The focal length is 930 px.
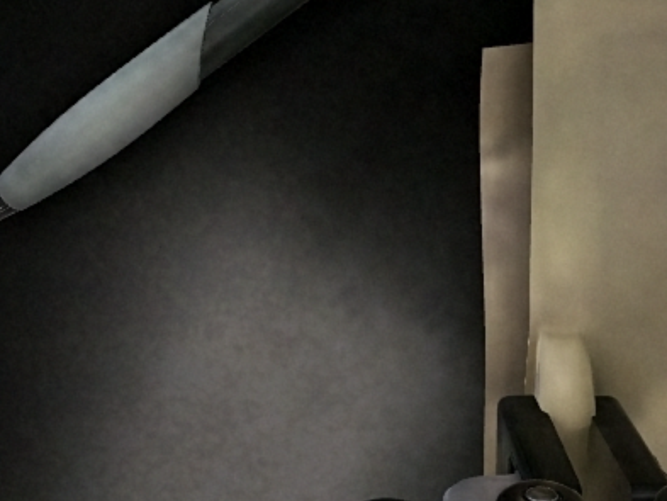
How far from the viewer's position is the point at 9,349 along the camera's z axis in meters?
0.180

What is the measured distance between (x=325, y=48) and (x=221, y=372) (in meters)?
0.064

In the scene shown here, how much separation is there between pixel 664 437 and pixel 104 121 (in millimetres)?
115

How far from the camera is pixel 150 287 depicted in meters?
0.175

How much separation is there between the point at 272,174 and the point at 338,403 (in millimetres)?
46

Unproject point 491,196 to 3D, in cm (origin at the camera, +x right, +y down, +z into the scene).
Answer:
(2.8, -1.0, 16.6)

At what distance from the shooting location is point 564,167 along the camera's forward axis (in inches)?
6.14

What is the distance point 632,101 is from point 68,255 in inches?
4.13

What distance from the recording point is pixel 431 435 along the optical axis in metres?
0.179

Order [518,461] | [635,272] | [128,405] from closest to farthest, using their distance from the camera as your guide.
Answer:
[518,461] < [635,272] < [128,405]

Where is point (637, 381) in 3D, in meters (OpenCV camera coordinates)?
(0.055, 0.024, 0.165)

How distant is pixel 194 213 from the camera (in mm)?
172

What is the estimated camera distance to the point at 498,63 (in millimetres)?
157

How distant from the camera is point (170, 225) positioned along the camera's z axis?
0.172 meters

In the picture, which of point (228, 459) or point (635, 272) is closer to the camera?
point (635, 272)

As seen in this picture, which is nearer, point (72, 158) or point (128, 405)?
point (72, 158)

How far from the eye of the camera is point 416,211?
0.169 m

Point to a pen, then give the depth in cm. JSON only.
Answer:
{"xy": [180, 48], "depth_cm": 15.4}
